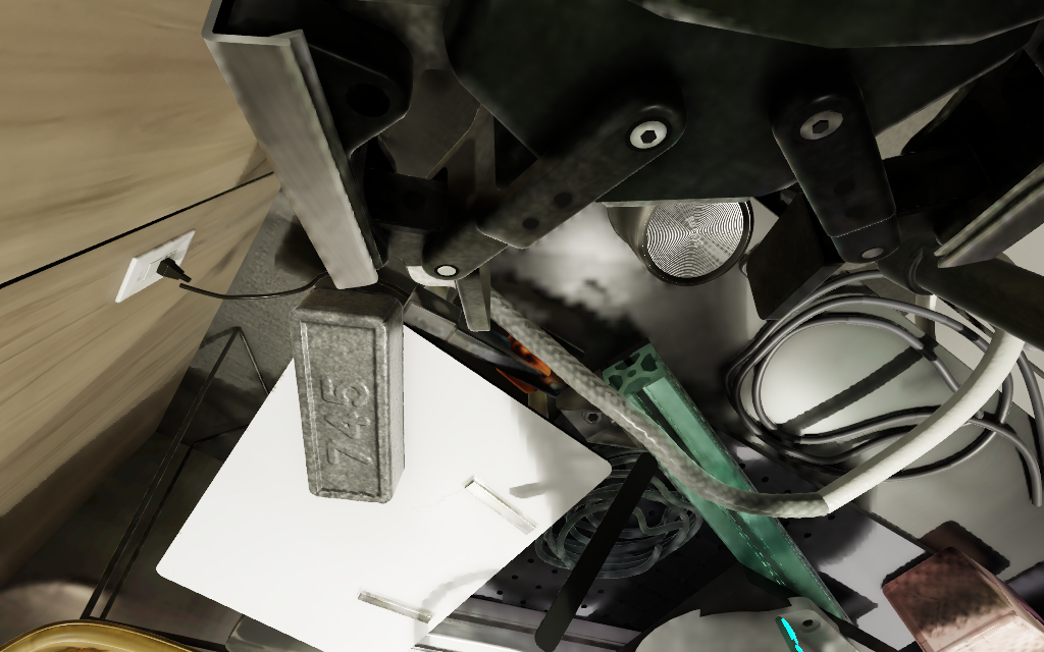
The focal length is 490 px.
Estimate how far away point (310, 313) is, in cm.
24.3
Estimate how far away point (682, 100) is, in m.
0.07
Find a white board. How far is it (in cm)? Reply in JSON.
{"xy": [458, 458], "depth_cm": 31.5}
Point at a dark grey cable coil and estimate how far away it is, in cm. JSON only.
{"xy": [771, 341], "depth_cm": 33.0}
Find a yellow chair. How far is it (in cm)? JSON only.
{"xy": [100, 635], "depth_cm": 69.6}
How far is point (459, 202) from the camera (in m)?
0.10
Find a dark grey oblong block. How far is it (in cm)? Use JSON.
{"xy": [337, 338], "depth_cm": 25.0}
